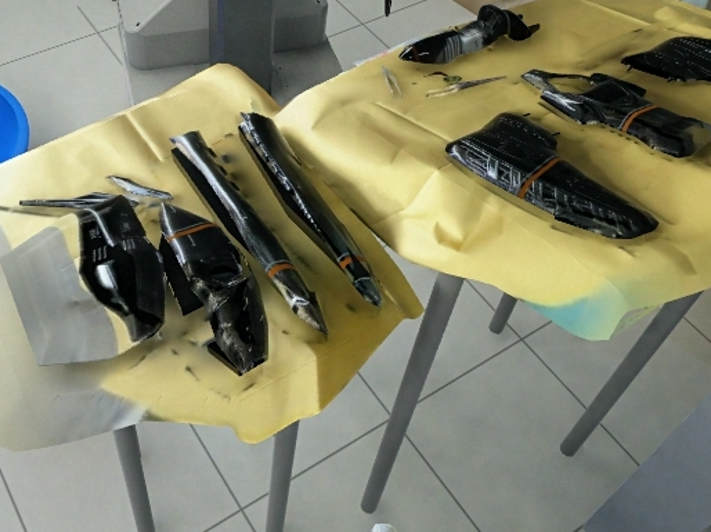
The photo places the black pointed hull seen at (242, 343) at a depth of 82.2 centimetres.
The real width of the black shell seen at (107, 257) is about 16.7 centimetres.
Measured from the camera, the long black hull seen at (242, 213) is 93.9 centimetres away.
